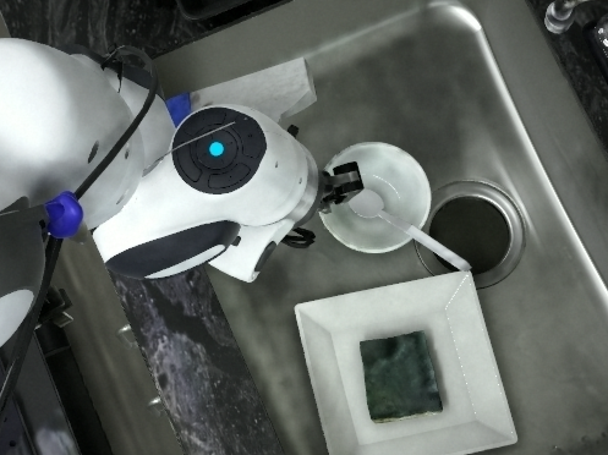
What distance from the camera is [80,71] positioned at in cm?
85.6

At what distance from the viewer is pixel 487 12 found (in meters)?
1.526

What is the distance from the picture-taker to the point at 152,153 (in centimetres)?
114.5

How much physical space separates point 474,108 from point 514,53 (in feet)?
0.269

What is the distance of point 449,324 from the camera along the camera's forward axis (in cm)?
148.4

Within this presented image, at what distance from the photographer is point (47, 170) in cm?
82.8

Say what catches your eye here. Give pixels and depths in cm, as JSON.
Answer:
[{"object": "white spoon", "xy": [372, 201], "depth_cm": 150.8}, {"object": "sponge", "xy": [404, 378], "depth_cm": 145.0}]

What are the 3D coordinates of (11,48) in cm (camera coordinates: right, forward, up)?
(-16.8, 82.9, 10.3)

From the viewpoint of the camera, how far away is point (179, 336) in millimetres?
1345

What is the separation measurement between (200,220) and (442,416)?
0.445 m

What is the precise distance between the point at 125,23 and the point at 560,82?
43.3 centimetres

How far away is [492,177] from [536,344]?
18.3 centimetres

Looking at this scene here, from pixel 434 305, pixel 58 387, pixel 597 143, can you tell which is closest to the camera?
pixel 597 143

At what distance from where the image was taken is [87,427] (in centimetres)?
217.6

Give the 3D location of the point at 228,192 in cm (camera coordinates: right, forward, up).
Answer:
(-5.7, 108.8, 2.6)

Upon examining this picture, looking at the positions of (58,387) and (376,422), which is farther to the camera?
(58,387)

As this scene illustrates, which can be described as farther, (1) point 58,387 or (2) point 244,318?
(1) point 58,387

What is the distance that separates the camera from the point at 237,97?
1276 millimetres
